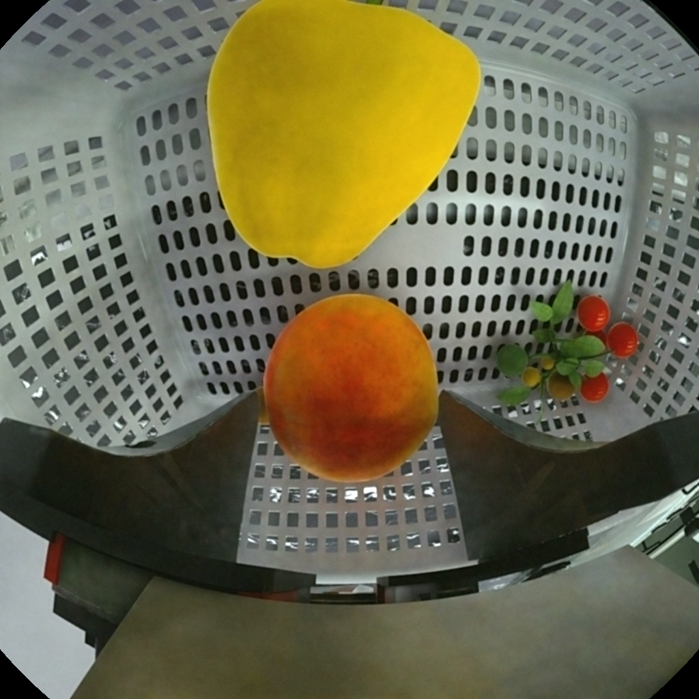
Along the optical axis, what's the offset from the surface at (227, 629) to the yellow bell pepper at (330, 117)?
1.4 inches

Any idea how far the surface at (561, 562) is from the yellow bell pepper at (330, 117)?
35.4 inches

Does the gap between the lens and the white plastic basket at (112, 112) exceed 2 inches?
Yes

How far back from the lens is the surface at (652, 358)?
7.3 inches

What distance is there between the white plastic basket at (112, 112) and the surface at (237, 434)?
6.4 inches

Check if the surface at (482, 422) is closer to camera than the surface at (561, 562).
Yes

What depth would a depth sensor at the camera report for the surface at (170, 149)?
4.3 inches

